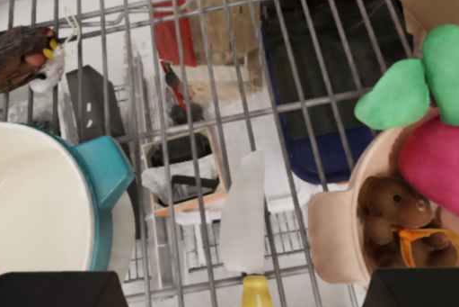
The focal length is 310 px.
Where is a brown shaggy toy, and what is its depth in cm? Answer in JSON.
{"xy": [18, 56], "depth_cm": 19.8}
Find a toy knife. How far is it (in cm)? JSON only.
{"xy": [242, 198], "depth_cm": 19.2}
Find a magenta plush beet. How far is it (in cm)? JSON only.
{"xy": [447, 152], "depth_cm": 13.6}
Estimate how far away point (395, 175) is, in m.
0.186
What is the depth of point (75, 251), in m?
0.195
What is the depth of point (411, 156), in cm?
15.4
